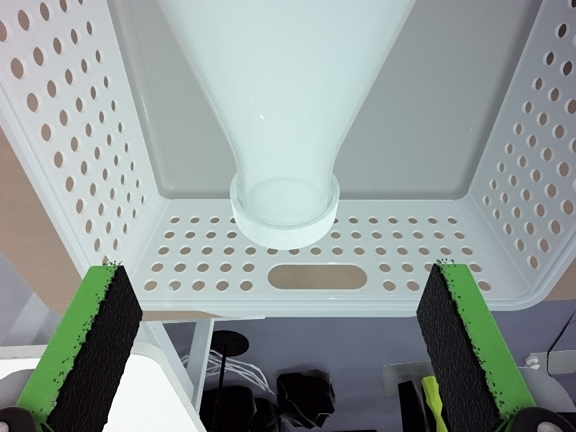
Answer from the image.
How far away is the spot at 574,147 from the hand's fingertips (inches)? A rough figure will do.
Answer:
Approximately 8 inches.
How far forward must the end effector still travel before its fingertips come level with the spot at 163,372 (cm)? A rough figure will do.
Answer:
15 centimeters along the approach axis.
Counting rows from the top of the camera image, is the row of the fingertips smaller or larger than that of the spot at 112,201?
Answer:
The row number is larger for the fingertips.
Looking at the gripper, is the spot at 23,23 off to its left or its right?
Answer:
Should be left.
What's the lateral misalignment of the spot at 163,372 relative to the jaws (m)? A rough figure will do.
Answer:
My estimate is 0.15 meters to the left.
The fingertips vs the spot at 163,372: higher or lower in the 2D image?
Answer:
The fingertips are higher in the 2D image.
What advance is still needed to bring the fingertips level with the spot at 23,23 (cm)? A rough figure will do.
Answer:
10 centimeters.
